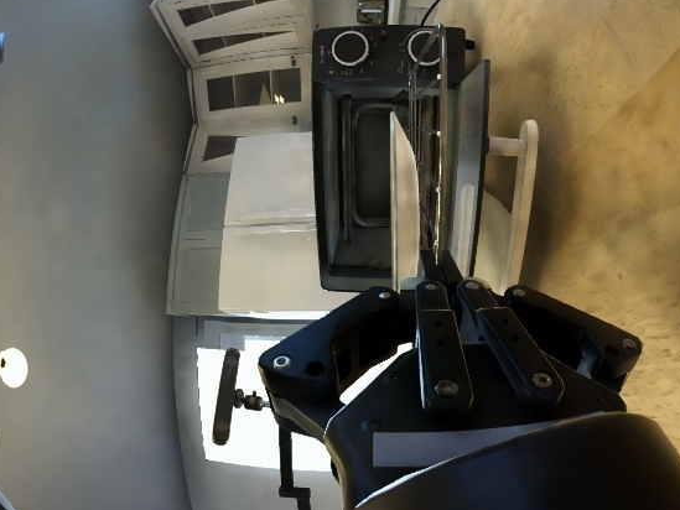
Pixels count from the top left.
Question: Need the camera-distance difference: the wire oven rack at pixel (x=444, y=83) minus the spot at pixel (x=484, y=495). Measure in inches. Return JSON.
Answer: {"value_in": 3.3}

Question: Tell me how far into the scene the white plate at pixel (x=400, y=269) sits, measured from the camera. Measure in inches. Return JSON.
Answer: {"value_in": 7.5}

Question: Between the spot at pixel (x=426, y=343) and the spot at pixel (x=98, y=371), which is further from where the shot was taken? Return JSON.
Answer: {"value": "spot at pixel (x=98, y=371)"}

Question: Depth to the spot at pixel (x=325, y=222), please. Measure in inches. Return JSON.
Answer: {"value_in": 17.5}

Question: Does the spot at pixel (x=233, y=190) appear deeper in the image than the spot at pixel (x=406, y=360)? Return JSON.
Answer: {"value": true}

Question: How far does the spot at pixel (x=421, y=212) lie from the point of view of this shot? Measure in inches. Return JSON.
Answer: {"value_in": 20.5}

